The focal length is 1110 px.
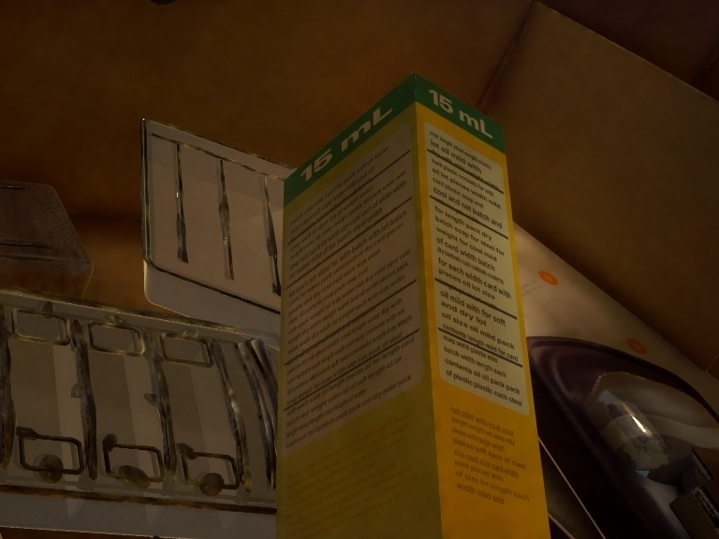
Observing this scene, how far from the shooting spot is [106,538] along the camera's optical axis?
213mm

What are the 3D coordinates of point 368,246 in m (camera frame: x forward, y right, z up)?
(0.214, 0.002, 0.004)

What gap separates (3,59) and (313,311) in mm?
101

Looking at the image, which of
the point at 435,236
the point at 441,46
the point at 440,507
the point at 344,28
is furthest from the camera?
the point at 441,46

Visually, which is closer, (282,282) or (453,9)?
(282,282)

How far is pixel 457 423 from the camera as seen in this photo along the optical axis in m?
0.183

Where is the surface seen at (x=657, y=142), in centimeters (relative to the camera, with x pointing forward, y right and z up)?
(31.9, 8.5, 3.6)

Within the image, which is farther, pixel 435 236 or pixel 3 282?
pixel 3 282

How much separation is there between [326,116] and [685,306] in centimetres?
11.8

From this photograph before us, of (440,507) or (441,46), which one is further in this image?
(441,46)

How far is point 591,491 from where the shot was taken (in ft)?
0.747

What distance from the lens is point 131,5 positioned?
0.267 m

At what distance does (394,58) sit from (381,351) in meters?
0.143

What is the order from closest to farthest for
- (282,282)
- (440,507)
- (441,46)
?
(440,507)
(282,282)
(441,46)

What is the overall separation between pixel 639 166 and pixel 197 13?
0.135 m

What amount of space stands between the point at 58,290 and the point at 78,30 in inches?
2.49

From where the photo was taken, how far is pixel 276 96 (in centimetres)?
30.8

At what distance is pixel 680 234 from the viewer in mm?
320

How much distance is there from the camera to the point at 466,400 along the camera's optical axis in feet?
0.616

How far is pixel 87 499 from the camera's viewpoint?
18.8 cm

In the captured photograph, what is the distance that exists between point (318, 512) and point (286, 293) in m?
0.053

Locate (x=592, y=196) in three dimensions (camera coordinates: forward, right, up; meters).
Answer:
(0.336, 0.070, 0.022)

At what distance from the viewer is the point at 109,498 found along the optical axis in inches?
7.48
